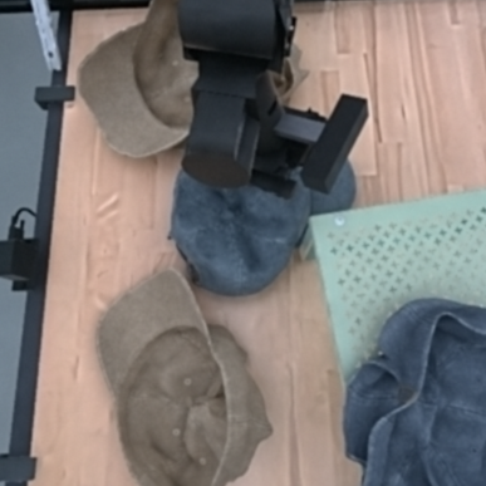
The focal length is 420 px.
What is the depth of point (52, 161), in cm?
63.0
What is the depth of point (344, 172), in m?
0.562
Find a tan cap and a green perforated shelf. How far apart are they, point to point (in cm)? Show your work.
Tan cap: pixel (160, 379), depth ≈ 52.7 cm
Green perforated shelf: pixel (337, 307), depth ≈ 41.2 cm
Difference in the image plane ≈ 22.6 cm
Depth difference = 52.7 - 41.2 = 11.5 cm
Straight-line distance = sqrt(difference in the image plane^2 + depth difference^2) = sqrt(22.6^2 + 11.5^2) = 25.4 cm
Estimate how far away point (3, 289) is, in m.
1.442
